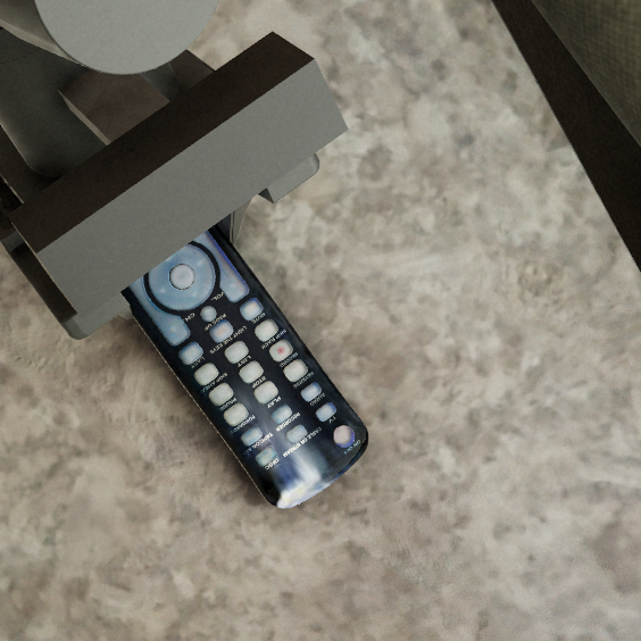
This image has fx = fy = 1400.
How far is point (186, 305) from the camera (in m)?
0.541
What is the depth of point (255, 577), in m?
0.556
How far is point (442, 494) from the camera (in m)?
0.566
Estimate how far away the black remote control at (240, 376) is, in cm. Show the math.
Real span ≈ 4.8 cm
Edges: (199, 407), (298, 335)
Apparent span = √((298 − 199)² + (407 − 335)²) = 122 px
Depth = focal length × real span / apparent span = 1400 × 4.8 / 122 = 55.1 cm
